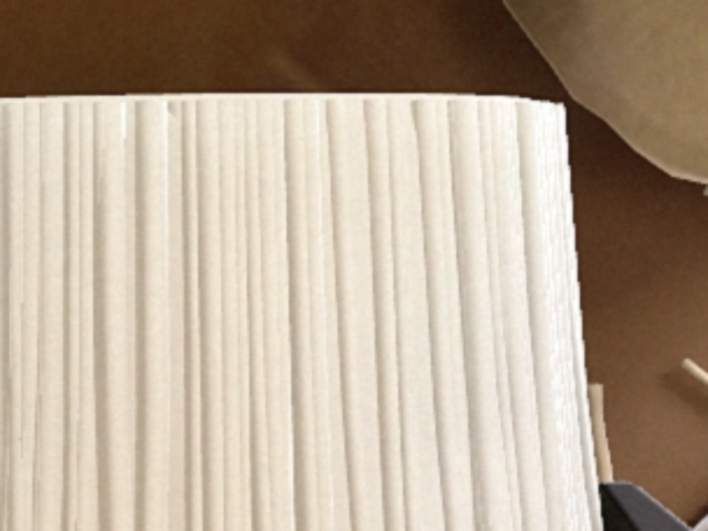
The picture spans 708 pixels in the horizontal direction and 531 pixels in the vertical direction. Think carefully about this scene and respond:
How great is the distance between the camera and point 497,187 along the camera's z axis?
0.106 meters

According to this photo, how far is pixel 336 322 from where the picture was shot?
0.098 meters

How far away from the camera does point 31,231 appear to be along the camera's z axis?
0.094 metres

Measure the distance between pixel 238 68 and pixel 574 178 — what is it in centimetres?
5.4

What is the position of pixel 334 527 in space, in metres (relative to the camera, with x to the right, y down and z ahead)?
(-0.001, 0.017, 0.098)

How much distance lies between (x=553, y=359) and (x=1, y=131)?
0.043m

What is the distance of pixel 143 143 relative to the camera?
0.309ft

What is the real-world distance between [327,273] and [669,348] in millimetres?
153

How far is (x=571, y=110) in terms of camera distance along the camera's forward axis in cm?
23.3

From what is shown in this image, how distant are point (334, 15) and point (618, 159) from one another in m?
0.048

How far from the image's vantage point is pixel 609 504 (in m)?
0.124

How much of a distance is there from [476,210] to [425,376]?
0.012 metres

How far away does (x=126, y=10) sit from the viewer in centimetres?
23.0

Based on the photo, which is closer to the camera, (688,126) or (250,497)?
(250,497)

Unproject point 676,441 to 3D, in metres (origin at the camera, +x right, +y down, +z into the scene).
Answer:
(0.050, 0.027, 0.245)

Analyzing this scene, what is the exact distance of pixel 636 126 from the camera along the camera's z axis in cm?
20.1

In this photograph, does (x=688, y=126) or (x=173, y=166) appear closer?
(x=173, y=166)

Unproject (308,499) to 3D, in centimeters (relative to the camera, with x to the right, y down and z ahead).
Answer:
(-0.3, 1.5, 9.7)

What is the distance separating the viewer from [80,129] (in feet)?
0.309
